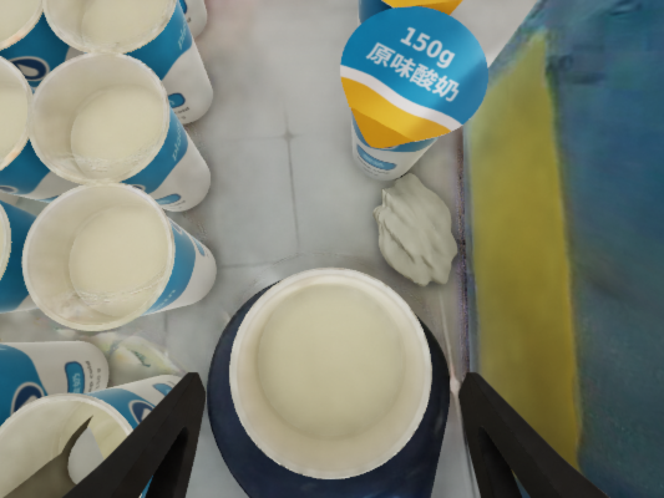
3D distance between the spot at pixel x=165, y=415 and the sealed cup @ x=437, y=82 ... 7.1 inches
the sealed cup @ x=437, y=82-the spot at pixel x=638, y=52 closer to camera ... The spot at pixel x=638, y=52
direct distance the spot at pixel x=414, y=120–the open cup @ x=75, y=130 ... 7.4 inches
farther one between the spot at pixel x=414, y=120 and the spot at pixel x=345, y=494 ... The spot at pixel x=345, y=494
camera range gap the spot at pixel x=65, y=57 over the spot at pixel x=165, y=415 ... 4.4 inches
Distance (the spot at pixel x=358, y=57, the spot at pixel x=638, y=52) ... 4.4 inches
